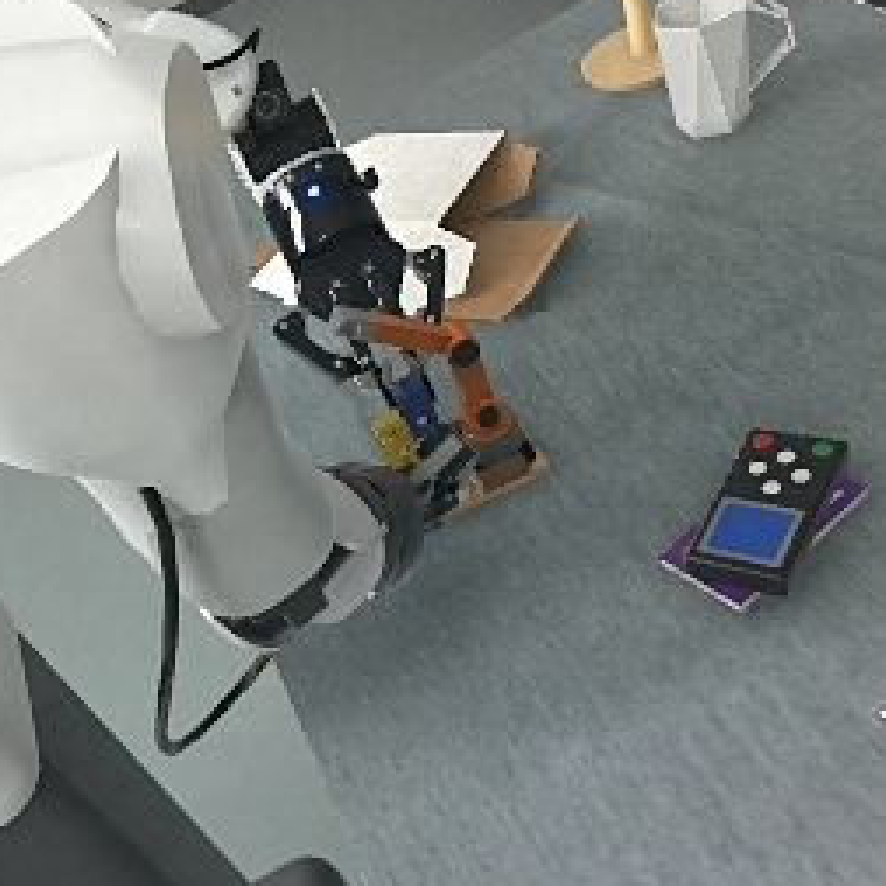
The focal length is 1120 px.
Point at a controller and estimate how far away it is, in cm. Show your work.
Location: (737, 534)
Edges: (721, 488), (815, 531)
Size in the image = sqrt((815 - 721)**2 + (531 - 488)**2) = 103 px
Real size ~ 6.1 cm
Distance from the camera = focal length * real size / size in the image = 1120 * 6.1 / 103 = 66.3 cm
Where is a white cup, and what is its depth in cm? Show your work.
Location: (695, 43)
Edges: (665, 69), (794, 39)
Size in the image = sqrt((794 - 665)**2 + (69 - 39)**2) = 132 px
Real size ~ 10.8 cm
Distance from the camera = focal length * real size / size in the image = 1120 * 10.8 / 132 = 91.6 cm
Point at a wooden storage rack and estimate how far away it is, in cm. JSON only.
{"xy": [628, 47], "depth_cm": 110.5}
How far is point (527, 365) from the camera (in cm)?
85.5
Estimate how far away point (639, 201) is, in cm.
94.5
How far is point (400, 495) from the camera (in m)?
0.570
